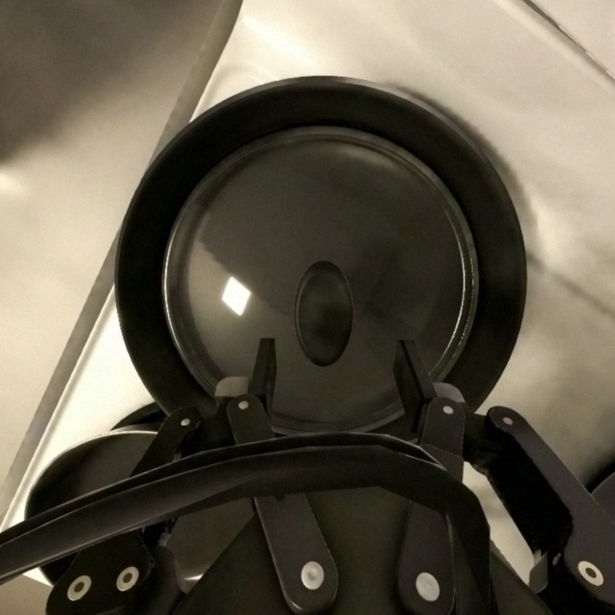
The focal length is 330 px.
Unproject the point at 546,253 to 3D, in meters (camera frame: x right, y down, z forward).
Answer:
(0.188, -0.042, 0.258)

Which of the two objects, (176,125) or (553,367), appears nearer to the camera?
(176,125)

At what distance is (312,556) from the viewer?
7.5 centimetres

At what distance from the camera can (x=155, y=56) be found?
231 mm

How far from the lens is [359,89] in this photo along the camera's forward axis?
0.191 metres

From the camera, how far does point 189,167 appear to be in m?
0.221

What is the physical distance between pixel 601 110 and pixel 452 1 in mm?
86

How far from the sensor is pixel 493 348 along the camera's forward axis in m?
0.235

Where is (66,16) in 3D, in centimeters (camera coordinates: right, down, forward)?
(-16.1, -19.4, 22.7)

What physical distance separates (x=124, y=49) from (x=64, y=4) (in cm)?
4.4

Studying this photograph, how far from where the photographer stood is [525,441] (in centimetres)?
10.3

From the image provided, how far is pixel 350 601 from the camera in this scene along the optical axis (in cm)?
7.2

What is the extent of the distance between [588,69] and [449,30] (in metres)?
0.065

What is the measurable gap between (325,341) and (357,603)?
0.441ft

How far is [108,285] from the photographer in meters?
0.288

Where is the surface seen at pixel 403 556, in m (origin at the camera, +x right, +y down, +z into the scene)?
(0.022, 0.057, 0.075)

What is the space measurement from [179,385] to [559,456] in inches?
13.73

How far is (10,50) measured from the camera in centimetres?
23.1

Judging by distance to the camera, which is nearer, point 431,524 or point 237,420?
point 431,524

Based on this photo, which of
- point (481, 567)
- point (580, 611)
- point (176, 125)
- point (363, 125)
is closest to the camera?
point (481, 567)

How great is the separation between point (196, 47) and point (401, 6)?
141 mm

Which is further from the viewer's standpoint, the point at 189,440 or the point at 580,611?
the point at 189,440

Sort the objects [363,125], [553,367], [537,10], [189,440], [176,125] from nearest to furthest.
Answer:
[189,440]
[537,10]
[363,125]
[176,125]
[553,367]
